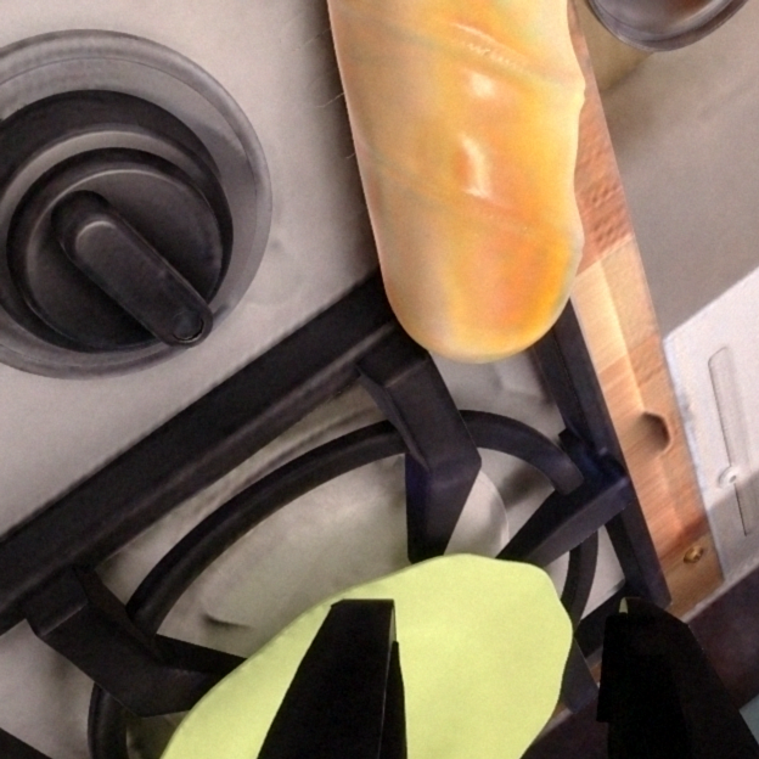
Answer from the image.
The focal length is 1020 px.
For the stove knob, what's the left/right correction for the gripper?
0.048 m left.
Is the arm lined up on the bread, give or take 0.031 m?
No.
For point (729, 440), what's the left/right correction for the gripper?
0.066 m right.
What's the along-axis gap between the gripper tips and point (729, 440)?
0.131 m.
